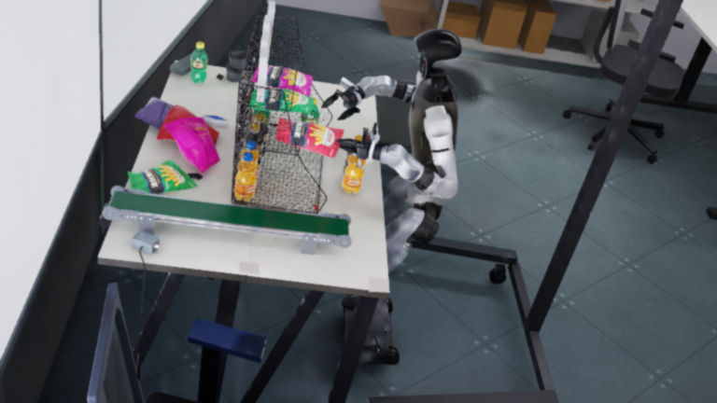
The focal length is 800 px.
How far does the orange juice bottle at <236, 193> lie from the point of view of this shot?
Answer: 242 cm
Between the green conveyor at <277, 221> and the green soda bottle at <200, 72>, which is nearer the lens?
Answer: the green conveyor
130 cm: is the purple chip bag at <155, 109> farther than that from the camera?
Answer: yes
Estimate the distance between the camera and the red chip bag at <307, 141>.
Answer: 232 cm
Is the distance from the camera to the green chip bag at <154, 182> smaller than the distance from the camera to the point at <517, 338>?
Answer: yes
